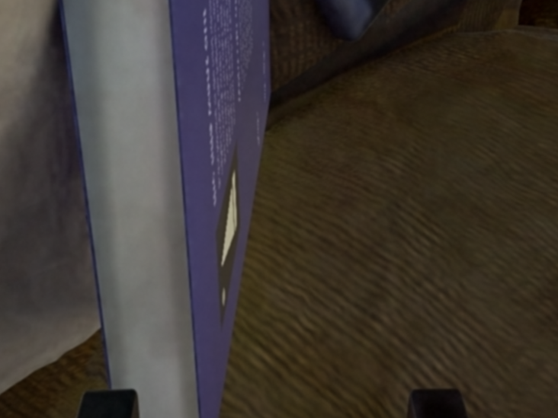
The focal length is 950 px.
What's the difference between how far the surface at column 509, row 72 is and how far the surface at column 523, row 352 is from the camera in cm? Roughly 12 cm.
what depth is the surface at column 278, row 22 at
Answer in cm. The depth is 39 cm.
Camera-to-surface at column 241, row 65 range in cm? Approximately 27 cm.
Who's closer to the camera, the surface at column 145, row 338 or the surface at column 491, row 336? Going with the surface at column 145, row 338.
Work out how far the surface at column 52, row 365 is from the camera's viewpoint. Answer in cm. About 33 cm.
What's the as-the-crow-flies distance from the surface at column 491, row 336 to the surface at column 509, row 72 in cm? That's roughly 16 cm.
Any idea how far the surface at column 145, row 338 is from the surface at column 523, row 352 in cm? The distance is about 17 cm.
